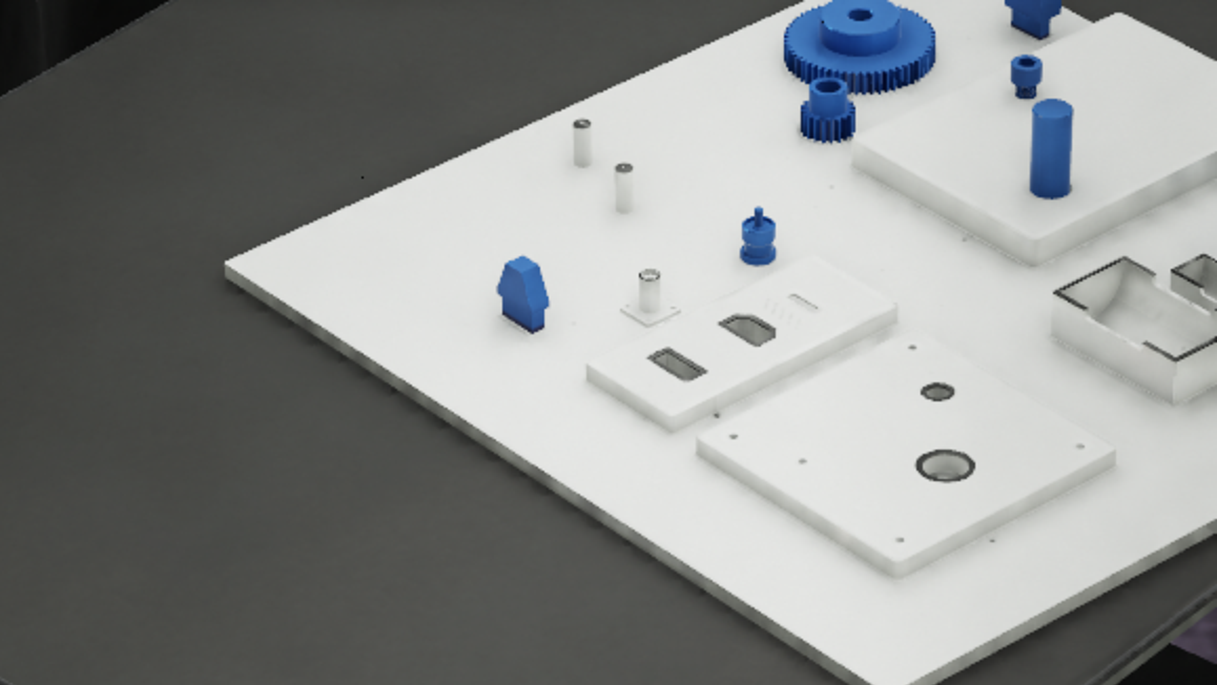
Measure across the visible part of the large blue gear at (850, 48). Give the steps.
Actual span ≈ 6.2 cm
Edge pixels: (784, 48), (934, 48)
Span in pixels = 934 - 784 = 150 px
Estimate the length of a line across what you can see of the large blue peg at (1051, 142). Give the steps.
Actual span ≈ 4.0 cm
Edge pixels: (1049, 199), (1053, 99)
Span in pixels = sqrt((1053 - 1049)^2 + (199 - 99)^2) = 100 px
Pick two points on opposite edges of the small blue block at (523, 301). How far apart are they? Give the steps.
Actual span ≈ 3.0 cm
Edge pixels: (512, 260), (533, 333)
Span in pixels = sqrt((533 - 512)^2 + (333 - 260)^2) = 76 px
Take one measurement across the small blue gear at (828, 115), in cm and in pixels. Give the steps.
Actual span ≈ 2.6 cm
Edge pixels: (828, 78), (828, 140)
Span in pixels = 140 - 78 = 62 px
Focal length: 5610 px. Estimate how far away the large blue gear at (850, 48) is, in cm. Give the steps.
Depth = focal length * actual span / span in pixels = 5610 * 6.2 / 150 = 231.9 cm
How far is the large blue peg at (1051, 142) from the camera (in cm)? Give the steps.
Depth = focal length * actual span / span in pixels = 5610 * 4.0 / 100 = 224.4 cm
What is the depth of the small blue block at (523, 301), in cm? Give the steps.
Depth = focal length * actual span / span in pixels = 5610 * 3.0 / 76 = 221.4 cm
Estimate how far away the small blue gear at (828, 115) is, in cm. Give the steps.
Depth = focal length * actual span / span in pixels = 5610 * 2.6 / 62 = 235.3 cm
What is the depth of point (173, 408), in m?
2.140
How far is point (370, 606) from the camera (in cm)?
203.0
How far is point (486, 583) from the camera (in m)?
2.039
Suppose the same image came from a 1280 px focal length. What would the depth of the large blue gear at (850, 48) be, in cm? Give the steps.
Depth = focal length * actual span / span in pixels = 1280 * 6.2 / 150 = 52.9 cm
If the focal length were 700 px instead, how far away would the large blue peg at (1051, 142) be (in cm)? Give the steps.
Depth = focal length * actual span / span in pixels = 700 * 4.0 / 100 = 28.0 cm
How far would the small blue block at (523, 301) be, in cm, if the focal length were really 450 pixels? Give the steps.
Depth = focal length * actual span / span in pixels = 450 * 3.0 / 76 = 17.8 cm
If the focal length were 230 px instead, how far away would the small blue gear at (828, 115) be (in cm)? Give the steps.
Depth = focal length * actual span / span in pixels = 230 * 2.6 / 62 = 9.6 cm
